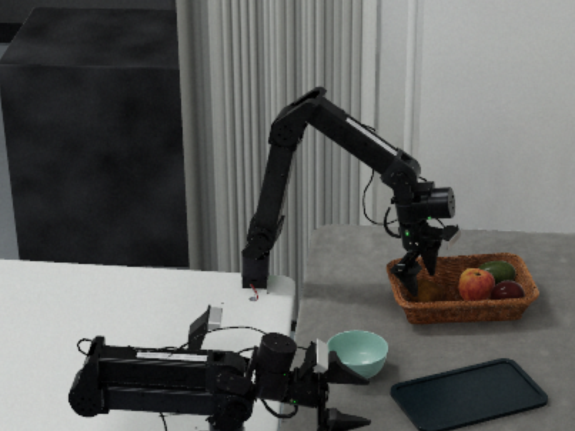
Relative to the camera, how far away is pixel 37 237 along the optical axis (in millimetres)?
4681

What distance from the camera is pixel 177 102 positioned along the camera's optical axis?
441.7cm

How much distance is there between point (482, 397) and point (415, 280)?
1.039 ft

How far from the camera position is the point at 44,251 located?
4.71 m

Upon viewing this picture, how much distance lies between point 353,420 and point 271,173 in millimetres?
666

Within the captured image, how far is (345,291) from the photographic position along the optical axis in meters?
3.11

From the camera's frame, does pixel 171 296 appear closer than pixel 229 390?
No

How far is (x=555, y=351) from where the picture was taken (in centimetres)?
289.7

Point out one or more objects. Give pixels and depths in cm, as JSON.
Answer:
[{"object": "dark rectangular tray", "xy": [480, 393], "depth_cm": 276.5}]

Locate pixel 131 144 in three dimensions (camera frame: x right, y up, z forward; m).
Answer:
(-0.482, 0.219, 4.497)

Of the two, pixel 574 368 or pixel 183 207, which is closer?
pixel 574 368

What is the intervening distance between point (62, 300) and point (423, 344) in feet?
2.51

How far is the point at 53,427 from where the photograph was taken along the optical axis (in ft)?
8.75

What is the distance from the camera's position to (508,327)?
2978mm

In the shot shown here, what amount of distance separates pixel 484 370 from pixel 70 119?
2.04 metres

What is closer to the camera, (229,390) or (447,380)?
(229,390)

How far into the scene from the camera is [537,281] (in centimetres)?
313.8

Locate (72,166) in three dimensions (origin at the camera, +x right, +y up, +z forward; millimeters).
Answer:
(-676, 154, 4549)
